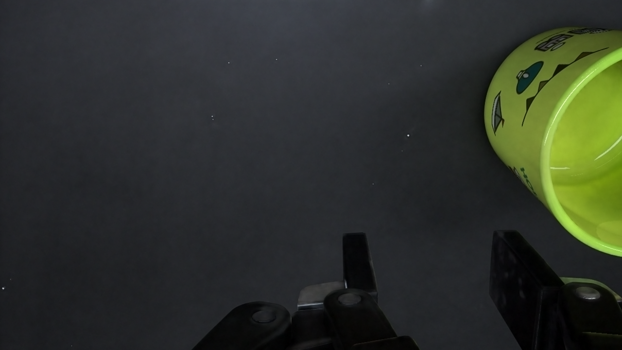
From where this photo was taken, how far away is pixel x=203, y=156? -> Pixel x=203, y=156 sits about 32.2 centimetres away.
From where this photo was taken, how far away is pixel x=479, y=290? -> Pixel x=479, y=290 sits about 33.9 centimetres away.
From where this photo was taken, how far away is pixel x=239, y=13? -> Pixel x=239, y=13 sits about 29.8 centimetres away.
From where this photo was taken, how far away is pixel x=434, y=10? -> Pixel x=434, y=10 sits about 29.3 centimetres away.
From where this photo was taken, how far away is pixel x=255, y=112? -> Pixel x=255, y=112 sits about 31.3 centimetres away.
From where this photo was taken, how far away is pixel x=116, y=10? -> Pixel x=116, y=10 sits about 30.0 centimetres away.
